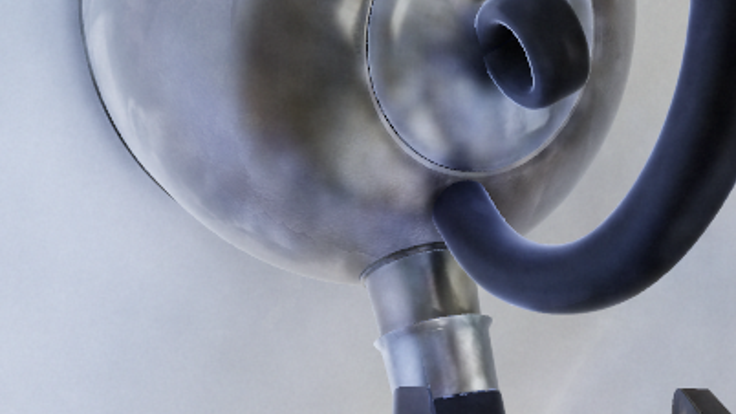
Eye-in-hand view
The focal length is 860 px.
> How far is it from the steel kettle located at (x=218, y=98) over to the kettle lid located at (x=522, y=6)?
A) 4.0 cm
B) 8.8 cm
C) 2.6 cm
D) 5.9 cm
B)
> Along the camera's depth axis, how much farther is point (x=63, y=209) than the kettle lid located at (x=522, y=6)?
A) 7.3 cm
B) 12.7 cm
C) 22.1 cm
B)
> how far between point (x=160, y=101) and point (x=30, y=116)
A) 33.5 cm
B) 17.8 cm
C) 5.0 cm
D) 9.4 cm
D)
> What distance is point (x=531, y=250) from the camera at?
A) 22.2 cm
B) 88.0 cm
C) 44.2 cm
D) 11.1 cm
A)
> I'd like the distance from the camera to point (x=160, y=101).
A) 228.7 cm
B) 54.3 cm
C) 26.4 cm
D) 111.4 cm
C)
